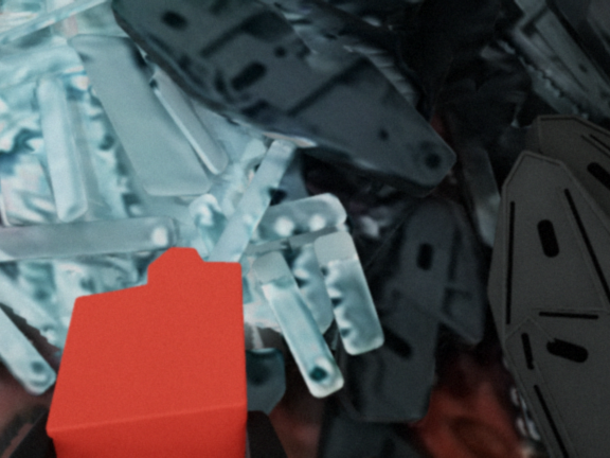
The translucent strip at (63, 161) is located fourteen centimetres from the end effector's fingertips.
Horizontally, the dark angular plate at (440, 248) is offset from the gripper to the right.
The along-axis distance from the fingertips to the dark angular plate at (440, 248) works out to eleven centimetres.
